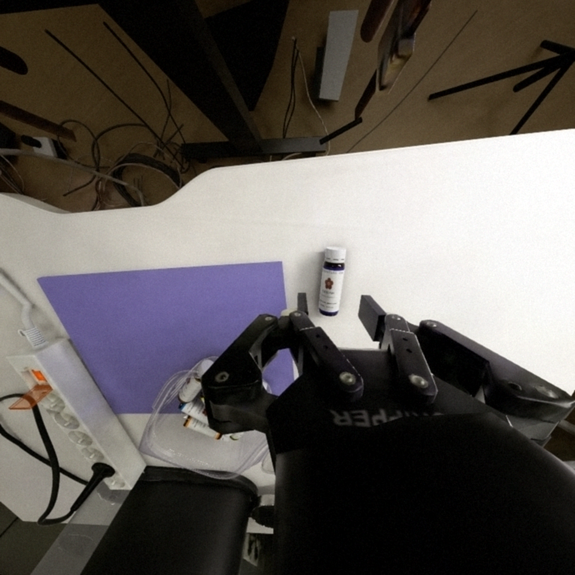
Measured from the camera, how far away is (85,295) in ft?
0.851

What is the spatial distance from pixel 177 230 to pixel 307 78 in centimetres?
90.1

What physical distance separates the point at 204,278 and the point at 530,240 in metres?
0.368

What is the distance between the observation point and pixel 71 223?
0.227 meters

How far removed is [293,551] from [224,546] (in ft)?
1.627

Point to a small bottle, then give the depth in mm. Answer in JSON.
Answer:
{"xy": [331, 296], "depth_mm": 215}

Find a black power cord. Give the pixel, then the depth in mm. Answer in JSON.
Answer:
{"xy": [44, 436], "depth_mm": 261}

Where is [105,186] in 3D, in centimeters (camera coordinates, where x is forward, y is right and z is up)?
(86.4, -82.2, 45.4)

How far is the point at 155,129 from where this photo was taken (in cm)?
80.9

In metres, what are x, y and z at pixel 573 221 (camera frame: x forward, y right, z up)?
(0.197, 0.293, 0.067)

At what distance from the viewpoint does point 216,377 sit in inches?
3.00

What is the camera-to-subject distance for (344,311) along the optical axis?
24.8 centimetres

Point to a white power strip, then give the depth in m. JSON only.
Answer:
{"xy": [46, 359], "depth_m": 0.264}

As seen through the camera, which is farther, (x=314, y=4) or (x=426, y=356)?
(x=314, y=4)

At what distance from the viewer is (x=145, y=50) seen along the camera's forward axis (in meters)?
0.272

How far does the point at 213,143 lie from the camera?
0.737 metres

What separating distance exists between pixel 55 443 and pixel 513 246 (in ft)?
2.727

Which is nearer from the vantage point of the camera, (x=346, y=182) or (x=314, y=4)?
(x=346, y=182)

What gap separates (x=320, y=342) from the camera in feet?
0.297

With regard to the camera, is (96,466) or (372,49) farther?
(372,49)
